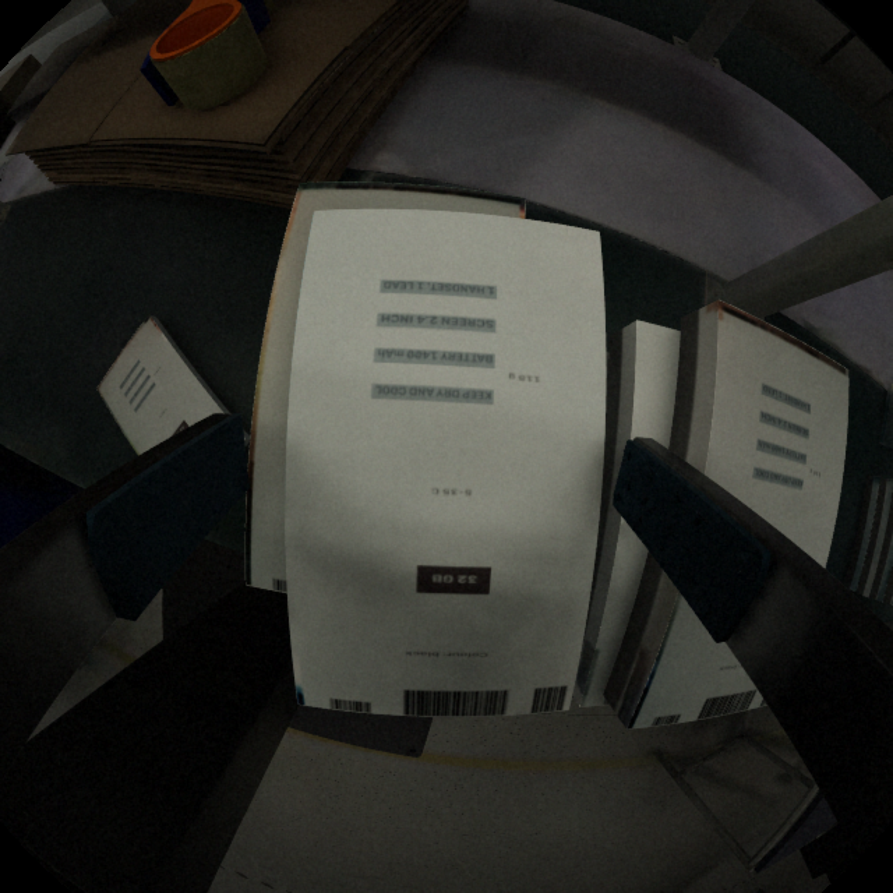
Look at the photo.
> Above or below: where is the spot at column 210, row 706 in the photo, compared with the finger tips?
Below
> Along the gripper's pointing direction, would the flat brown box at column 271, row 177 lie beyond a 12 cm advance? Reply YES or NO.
YES
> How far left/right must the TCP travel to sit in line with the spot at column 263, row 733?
Left by 17.4 cm
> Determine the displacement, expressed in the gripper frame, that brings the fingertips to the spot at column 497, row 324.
Right by 1.8 cm; up by 3.1 cm; forward by 2.2 cm
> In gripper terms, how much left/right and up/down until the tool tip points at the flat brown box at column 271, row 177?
Left by 12.8 cm; up by 15.0 cm
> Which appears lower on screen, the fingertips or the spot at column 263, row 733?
The spot at column 263, row 733
